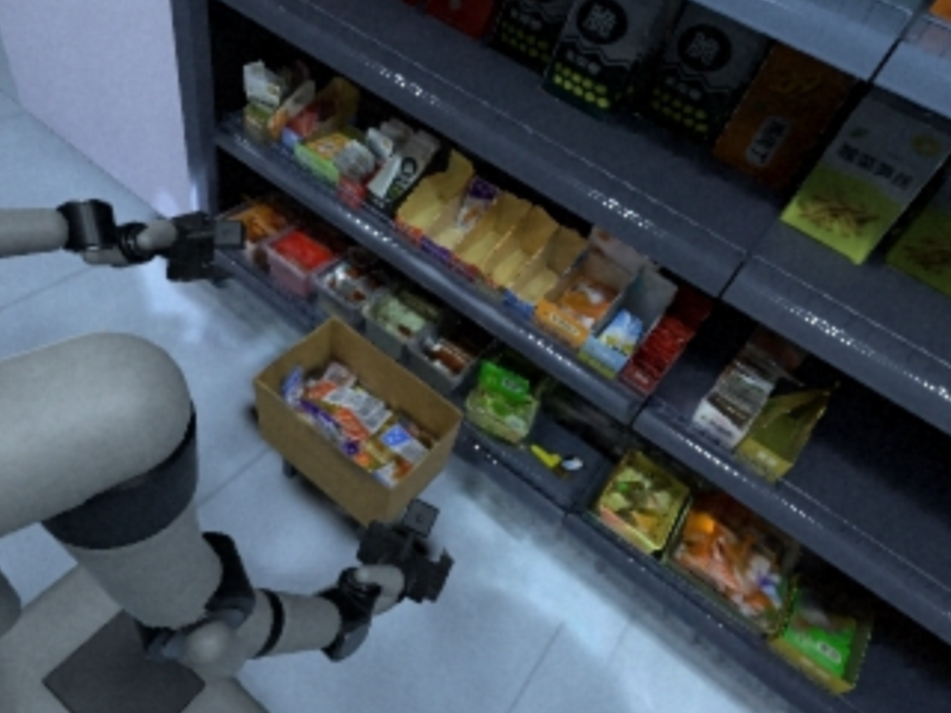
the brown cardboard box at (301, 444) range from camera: 1.32 m.
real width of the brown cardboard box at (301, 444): 0.42 m.
